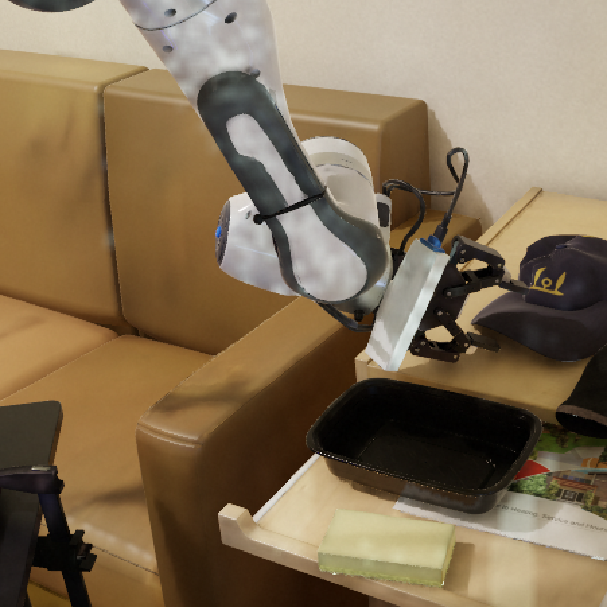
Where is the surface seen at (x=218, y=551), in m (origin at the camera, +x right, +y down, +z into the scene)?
(-0.099, 0.290, 1.293)

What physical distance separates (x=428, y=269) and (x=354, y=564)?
28.9 cm

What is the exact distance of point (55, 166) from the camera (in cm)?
202.0

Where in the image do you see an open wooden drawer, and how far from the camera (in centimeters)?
(504, 602), 95.2 centimeters

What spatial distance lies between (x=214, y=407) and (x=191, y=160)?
0.663 meters

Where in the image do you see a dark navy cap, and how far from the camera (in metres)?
(568, 308), 1.264 metres

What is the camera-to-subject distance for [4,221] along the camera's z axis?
2.156 m

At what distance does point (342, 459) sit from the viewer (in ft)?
3.547

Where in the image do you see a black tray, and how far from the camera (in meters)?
(460, 431), 1.162 meters

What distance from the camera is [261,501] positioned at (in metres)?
1.345

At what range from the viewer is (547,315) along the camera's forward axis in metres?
1.242

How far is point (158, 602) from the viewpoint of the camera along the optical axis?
146.9cm

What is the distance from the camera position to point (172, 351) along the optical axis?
1.964 m

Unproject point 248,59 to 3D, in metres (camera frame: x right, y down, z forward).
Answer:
(-0.045, -0.200, 0.894)

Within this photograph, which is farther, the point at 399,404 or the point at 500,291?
the point at 500,291

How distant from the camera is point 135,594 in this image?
4.899 feet

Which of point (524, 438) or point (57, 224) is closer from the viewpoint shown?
point (524, 438)

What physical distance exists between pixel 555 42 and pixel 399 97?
0.918 ft

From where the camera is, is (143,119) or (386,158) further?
(143,119)

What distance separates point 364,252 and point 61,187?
1175 millimetres
